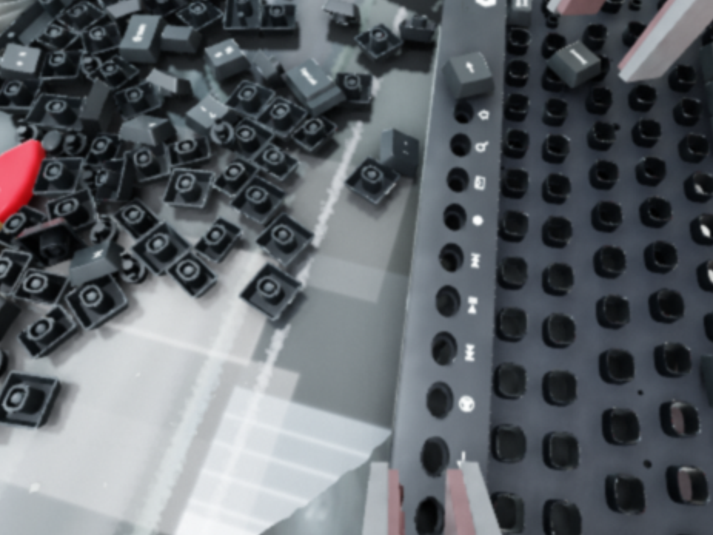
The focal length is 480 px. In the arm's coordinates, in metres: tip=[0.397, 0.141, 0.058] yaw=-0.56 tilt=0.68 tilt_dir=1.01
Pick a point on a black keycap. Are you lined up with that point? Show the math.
Black keycap: pixel (712, 60)
Going straight down, the gripper lands at: (414, 500)
Offset right in the picture ≈ 0.137 m
Offset up in the picture ≈ 0.175 m
Picture right, in the arm's axes = (cos(yaw), sin(yaw)) = (cos(-0.56), sin(-0.56)) = (0.847, -0.531)
Picture up, in the arm's axes = (-sin(yaw), cos(yaw)) = (0.531, 0.847)
Move = offset right × picture right + offset up × picture up = 0.137 × (0.847, -0.531) + 0.175 × (0.531, 0.847) = (0.209, 0.075) m
New position = tip + move = (0.397, 0.141) + (0.209, 0.075) = (0.606, 0.216) m
Distance to move = √(0.209² + 0.075²) = 0.222 m
Lined up (within 0.02 m)? 0.222 ≥ 0.02, so no
